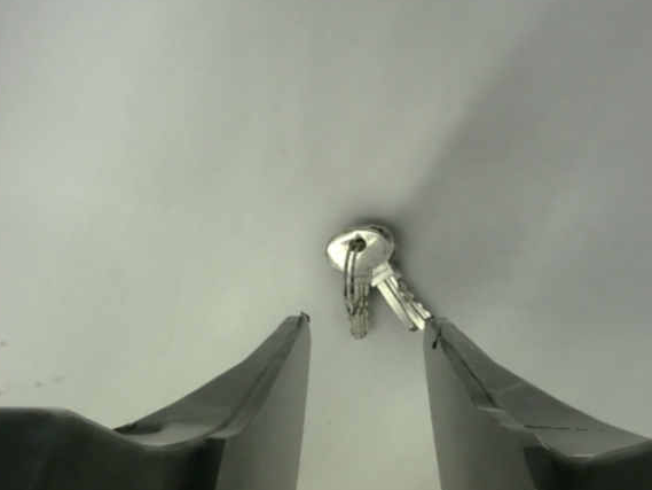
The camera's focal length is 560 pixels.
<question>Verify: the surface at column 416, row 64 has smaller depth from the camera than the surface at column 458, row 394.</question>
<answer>no</answer>
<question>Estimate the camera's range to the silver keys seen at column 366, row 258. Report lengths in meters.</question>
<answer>It's 0.180 m away.</answer>
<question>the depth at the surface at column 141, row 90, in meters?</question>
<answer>Roughly 0.170 m from the viewpoint.</answer>
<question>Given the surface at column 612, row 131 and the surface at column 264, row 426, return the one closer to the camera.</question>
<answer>the surface at column 264, row 426</answer>
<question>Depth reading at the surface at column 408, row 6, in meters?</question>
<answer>That's 0.155 m.</answer>
